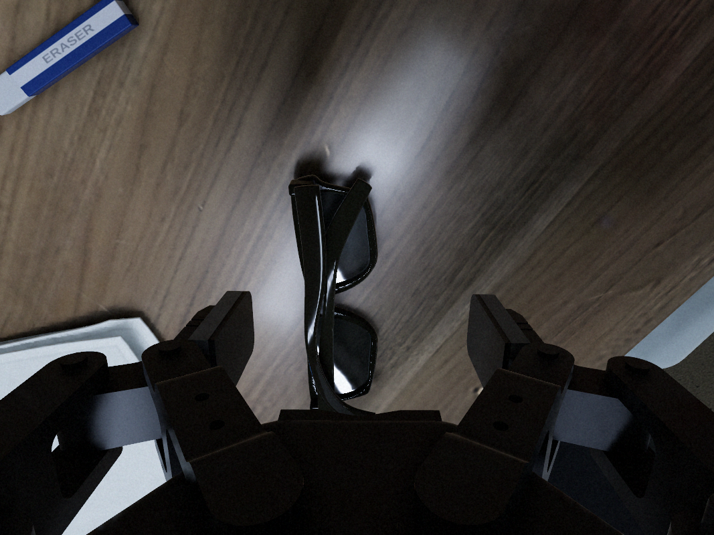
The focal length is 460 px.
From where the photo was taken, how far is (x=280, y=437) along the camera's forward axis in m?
0.080

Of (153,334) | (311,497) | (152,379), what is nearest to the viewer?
(311,497)

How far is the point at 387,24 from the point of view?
0.628 ft

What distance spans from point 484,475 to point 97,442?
0.086 metres

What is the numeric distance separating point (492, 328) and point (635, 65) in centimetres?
15.3

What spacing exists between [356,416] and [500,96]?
0.558 ft

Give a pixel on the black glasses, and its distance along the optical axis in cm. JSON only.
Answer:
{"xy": [333, 255], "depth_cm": 21.5}

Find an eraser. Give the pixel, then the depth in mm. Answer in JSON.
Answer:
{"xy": [89, 28], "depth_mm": 189}

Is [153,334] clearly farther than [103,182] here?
Yes

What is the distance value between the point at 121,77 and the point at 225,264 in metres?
0.098

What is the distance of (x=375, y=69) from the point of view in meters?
0.200

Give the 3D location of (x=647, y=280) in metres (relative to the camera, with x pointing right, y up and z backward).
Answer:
(0.161, -0.007, -0.246)

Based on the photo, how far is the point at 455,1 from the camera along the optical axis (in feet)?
0.612

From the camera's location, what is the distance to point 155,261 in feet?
0.808

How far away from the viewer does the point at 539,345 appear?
0.107 metres

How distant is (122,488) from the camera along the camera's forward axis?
31.1cm

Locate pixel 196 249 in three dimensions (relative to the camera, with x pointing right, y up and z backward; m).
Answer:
(-0.084, 0.009, -0.243)

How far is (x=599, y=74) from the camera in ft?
0.650

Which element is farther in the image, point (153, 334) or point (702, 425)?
point (153, 334)
